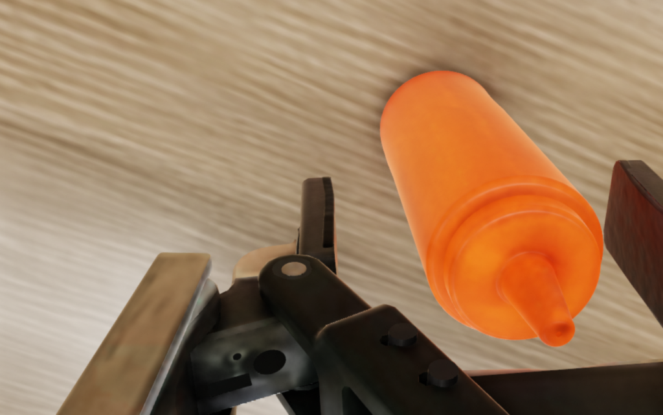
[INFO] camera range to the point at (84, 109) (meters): 0.216
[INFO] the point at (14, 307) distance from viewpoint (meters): 0.247
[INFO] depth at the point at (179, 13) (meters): 0.203
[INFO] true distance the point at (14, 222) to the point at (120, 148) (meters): 0.045
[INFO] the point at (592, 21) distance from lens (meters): 0.205
